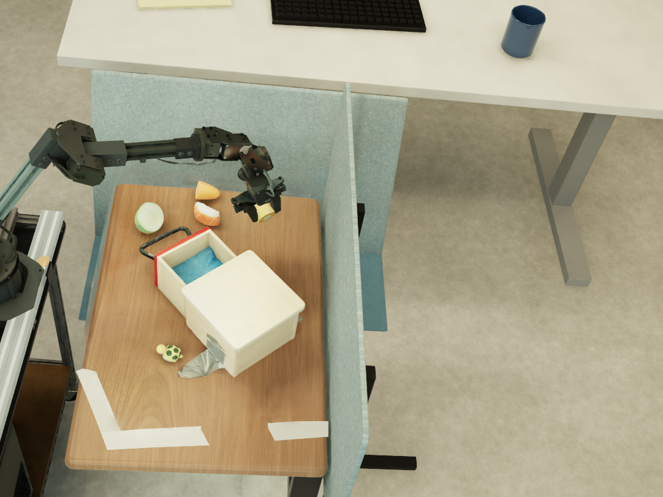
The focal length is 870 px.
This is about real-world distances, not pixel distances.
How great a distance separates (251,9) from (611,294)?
4.382ft

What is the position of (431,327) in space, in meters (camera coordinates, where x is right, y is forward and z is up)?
(0.273, 2.376, -0.218)

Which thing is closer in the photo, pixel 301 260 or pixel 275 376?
pixel 275 376

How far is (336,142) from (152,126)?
1.239 ft

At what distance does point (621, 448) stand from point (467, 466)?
1.377 feet

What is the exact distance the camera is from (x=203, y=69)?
183.9 centimetres

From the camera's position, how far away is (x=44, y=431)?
1859 millimetres

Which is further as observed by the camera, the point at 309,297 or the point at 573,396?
the point at 573,396

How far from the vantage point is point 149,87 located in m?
1.67

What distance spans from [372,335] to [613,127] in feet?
4.30

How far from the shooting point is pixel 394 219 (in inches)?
103.12

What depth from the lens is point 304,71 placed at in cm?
187.5

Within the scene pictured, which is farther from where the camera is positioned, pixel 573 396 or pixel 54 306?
pixel 573 396

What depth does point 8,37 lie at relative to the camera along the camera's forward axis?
292.5 cm

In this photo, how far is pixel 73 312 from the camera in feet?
7.41

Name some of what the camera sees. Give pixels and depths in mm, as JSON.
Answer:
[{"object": "black keyboard", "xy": [347, 11], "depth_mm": 2004}, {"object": "mug", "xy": [515, 32], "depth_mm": 1960}, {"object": "drawer box", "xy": [252, 297], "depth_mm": 1416}, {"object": "halved green vegetable", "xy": [144, 223], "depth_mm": 1575}]

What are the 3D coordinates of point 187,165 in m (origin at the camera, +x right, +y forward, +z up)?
(-0.291, 1.747, 0.167)

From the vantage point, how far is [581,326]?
2448 millimetres
